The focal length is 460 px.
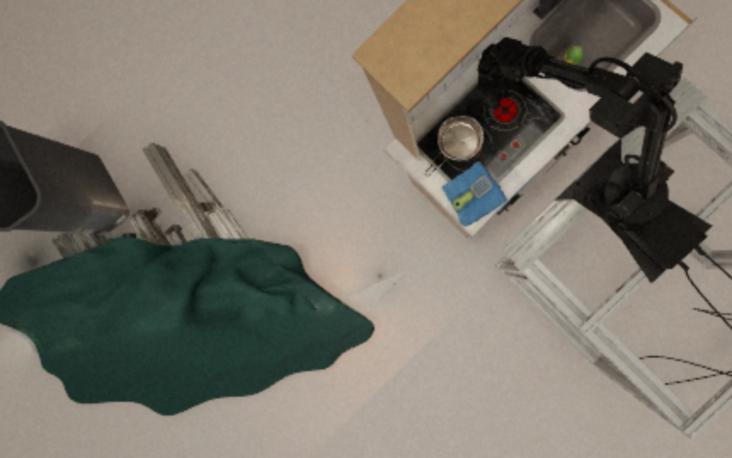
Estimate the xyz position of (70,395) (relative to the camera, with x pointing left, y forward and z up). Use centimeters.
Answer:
(104.3, 171.0, -59.1)

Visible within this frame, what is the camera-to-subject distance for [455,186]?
3.203 feet

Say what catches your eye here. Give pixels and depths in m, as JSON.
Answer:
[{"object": "green sheet", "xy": [102, 314], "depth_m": 1.601}, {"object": "metal pan", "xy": [465, 143], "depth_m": 0.984}, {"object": "blue cloth", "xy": [457, 184], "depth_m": 0.976}]

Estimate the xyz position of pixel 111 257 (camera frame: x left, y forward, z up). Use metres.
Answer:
(0.847, 1.600, -0.097)

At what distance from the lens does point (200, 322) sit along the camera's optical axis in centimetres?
152.0

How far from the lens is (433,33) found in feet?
1.94

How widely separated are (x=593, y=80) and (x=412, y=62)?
243 millimetres

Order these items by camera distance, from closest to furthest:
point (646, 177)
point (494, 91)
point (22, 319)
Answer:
point (646, 177) → point (494, 91) → point (22, 319)

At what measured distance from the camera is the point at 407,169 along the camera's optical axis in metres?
1.01

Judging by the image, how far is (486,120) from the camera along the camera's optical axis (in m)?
0.98

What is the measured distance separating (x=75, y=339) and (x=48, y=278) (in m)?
0.23

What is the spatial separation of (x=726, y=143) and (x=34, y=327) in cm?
216.2

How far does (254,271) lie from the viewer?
1.50 metres

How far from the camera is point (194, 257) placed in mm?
1538

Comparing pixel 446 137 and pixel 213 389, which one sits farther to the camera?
pixel 213 389

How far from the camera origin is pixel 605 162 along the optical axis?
87.7 centimetres

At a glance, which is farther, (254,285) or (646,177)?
(254,285)

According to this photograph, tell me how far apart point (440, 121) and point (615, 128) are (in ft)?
1.58
